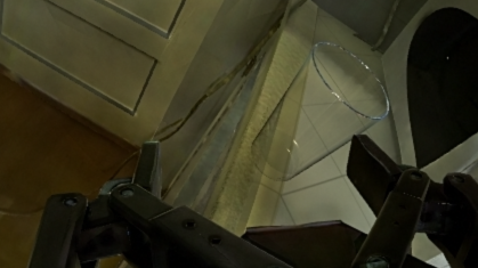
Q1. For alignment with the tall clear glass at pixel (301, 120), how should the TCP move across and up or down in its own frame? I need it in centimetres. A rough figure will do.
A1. Right by 6 cm, then down by 4 cm.

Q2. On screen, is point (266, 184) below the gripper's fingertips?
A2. Yes.

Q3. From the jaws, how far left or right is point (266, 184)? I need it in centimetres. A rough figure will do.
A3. Right by 5 cm.

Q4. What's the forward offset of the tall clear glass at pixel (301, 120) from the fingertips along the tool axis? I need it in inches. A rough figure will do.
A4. Approximately 5 in.

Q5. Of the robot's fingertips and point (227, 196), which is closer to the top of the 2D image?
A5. The robot's fingertips.

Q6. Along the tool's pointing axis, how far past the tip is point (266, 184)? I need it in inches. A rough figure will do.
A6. Approximately 6 in.

